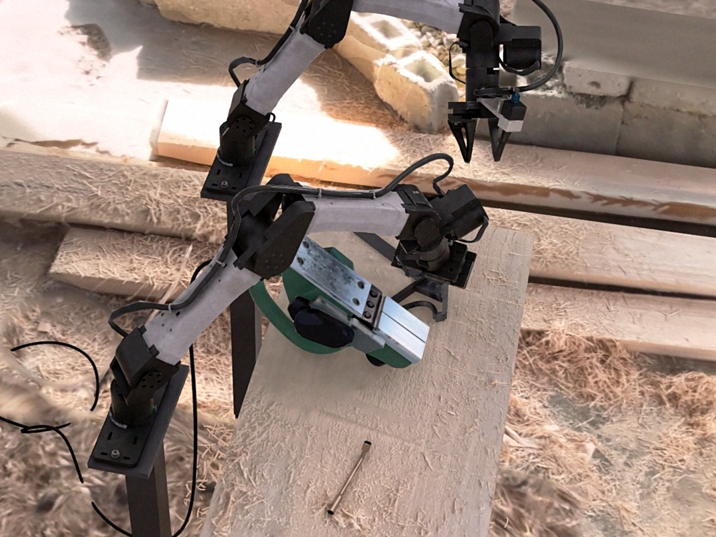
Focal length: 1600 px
Taking depth into account, what's the distance between the green electric hand planer at 339,293 and the spot at 556,193?
(1) 2.7 m (2) 1.5 m
(2) 1.5 m
Please tell me the depth of the green electric hand planer at 339,293 as seen from the camera.
(1) 5.3 m (2) 2.5 m (3) 1.1 m (4) 0.5 m
(2) 2.5 m
Give the depth of the long black bar at 440,293 relative to the camera.
(1) 14.6 m (2) 8.3 m (3) 2.7 m (4) 4.7 m
(3) 2.7 m
